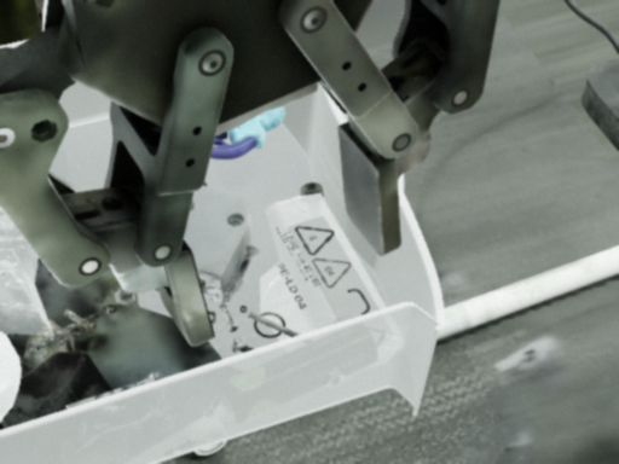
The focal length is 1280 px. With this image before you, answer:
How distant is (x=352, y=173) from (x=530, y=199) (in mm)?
1361

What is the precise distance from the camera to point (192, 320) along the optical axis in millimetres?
343

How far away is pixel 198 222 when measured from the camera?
42.1cm

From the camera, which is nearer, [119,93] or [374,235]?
[119,93]

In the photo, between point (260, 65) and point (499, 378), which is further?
point (499, 378)

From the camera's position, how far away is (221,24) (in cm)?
28.5

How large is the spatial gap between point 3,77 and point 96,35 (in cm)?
2.3

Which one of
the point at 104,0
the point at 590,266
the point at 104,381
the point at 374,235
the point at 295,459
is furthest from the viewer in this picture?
the point at 590,266

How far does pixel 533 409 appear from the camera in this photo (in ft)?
4.851

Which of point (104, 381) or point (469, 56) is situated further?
point (104, 381)

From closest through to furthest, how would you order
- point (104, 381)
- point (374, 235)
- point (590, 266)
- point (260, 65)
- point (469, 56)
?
1. point (260, 65)
2. point (469, 56)
3. point (374, 235)
4. point (104, 381)
5. point (590, 266)

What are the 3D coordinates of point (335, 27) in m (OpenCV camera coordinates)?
(0.006, -0.047, 0.293)

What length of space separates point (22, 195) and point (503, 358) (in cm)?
128.2

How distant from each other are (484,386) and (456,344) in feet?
0.210

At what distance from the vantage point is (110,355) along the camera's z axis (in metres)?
0.403

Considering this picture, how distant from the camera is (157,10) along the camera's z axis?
0.274 metres

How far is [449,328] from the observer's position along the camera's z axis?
1.510 meters

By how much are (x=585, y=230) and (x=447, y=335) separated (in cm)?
27.3

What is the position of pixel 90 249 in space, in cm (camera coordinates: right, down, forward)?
(-5.2, 0.4, 30.5)

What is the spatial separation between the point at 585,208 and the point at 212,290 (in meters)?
1.335

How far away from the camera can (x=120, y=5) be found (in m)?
0.269

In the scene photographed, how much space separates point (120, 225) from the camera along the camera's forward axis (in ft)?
1.028

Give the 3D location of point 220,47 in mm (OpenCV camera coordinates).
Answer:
(-19, -40, 281)
